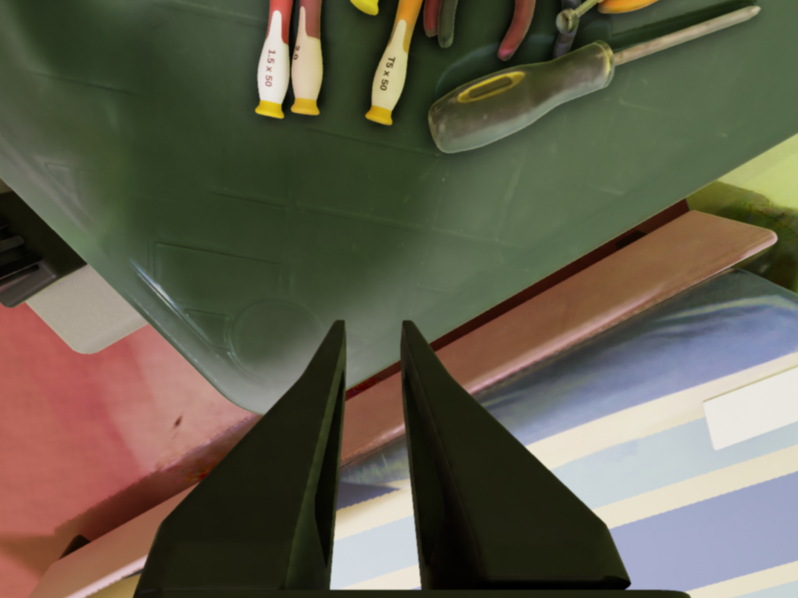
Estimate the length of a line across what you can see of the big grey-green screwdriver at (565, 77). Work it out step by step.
Real span: about 15.6 cm
Endpoints: (431, 132), (727, 13)
Span in pixels = sqrt((727 - 431)^2 + (132 - 13)^2) = 319 px
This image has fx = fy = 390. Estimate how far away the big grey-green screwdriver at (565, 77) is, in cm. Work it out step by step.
Distance from the camera = focal length * real span / span in pixels = 390 * 15.6 / 319 = 19.1 cm
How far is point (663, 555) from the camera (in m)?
0.743
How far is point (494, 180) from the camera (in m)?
0.224
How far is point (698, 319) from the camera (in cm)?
61.8
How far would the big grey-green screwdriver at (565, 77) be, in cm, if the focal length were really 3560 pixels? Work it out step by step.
Distance from the camera = focal length * real span / span in pixels = 3560 * 15.6 / 319 = 174.1 cm
